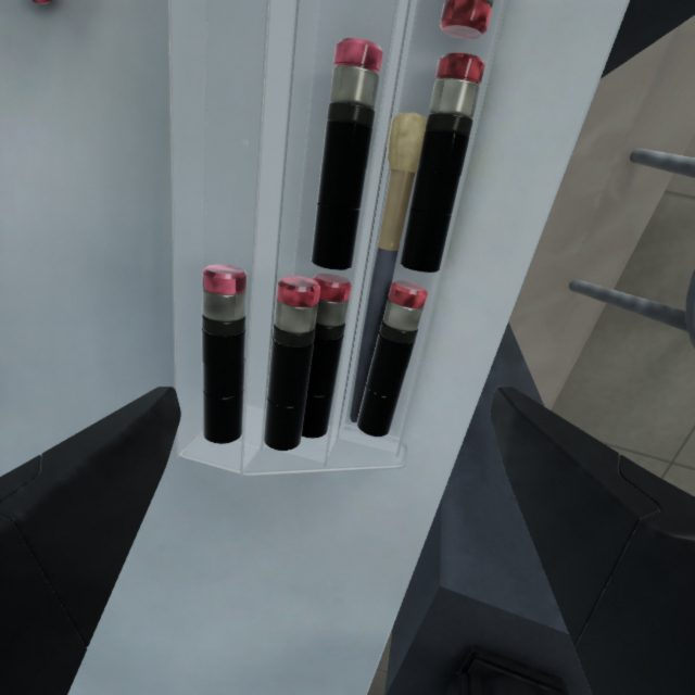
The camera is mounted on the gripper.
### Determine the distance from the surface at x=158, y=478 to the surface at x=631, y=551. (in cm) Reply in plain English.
The 3D distance between the surface at x=158, y=478 and the surface at x=631, y=551 comes to 9.9 centimetres.

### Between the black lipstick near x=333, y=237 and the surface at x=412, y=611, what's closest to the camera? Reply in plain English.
When the black lipstick near x=333, y=237 and the surface at x=412, y=611 are compared by distance to the camera, the closer is the black lipstick near x=333, y=237.

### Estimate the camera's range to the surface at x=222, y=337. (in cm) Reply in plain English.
In this image, the depth of the surface at x=222, y=337 is roughly 17.3 centimetres.

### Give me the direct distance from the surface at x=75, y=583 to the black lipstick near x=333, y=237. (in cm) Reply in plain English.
Between the surface at x=75, y=583 and the black lipstick near x=333, y=237, the distance is 13.7 centimetres.

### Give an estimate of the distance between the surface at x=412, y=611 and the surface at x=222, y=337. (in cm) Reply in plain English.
The distance from the surface at x=412, y=611 to the surface at x=222, y=337 is 28.7 centimetres.

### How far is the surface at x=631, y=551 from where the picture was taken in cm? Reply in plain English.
The z-distance from the camera to the surface at x=631, y=551 is 6.6 centimetres.

